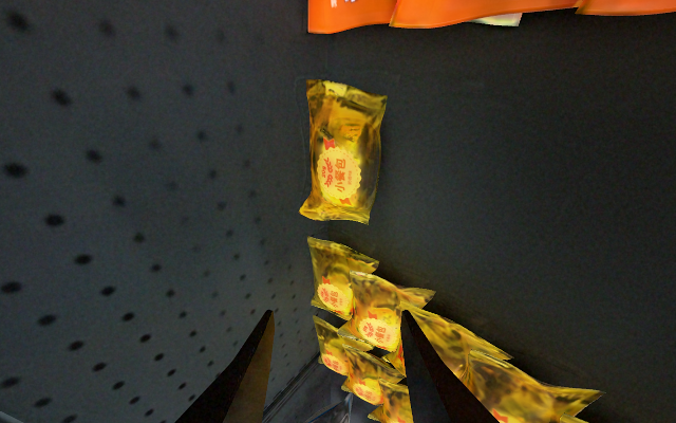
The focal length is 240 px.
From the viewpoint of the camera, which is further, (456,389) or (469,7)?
(469,7)

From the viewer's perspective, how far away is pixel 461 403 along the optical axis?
2.79 inches

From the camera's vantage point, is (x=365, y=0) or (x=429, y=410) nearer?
(x=429, y=410)

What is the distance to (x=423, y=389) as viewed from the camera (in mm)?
86

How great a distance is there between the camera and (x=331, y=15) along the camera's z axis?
0.520 feet

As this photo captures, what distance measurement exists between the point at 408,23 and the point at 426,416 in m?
0.176

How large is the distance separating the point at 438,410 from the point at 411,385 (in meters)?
0.026

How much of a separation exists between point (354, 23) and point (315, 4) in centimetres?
3.3

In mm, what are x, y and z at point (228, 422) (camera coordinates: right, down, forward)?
(-32, 62, 70)

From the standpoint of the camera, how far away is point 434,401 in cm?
7.7

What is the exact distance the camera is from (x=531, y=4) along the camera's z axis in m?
0.098

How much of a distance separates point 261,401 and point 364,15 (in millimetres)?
210

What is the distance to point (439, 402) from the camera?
0.241ft

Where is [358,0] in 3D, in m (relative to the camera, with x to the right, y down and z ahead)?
(0.012, -0.126, 0.142)

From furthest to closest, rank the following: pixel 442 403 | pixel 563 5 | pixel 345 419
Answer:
pixel 345 419 > pixel 563 5 > pixel 442 403

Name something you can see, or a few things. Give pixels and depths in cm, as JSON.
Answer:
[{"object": "bun packet", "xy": [374, 317], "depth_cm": 22.2}]

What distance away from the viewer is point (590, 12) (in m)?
0.082

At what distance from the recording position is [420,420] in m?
0.089
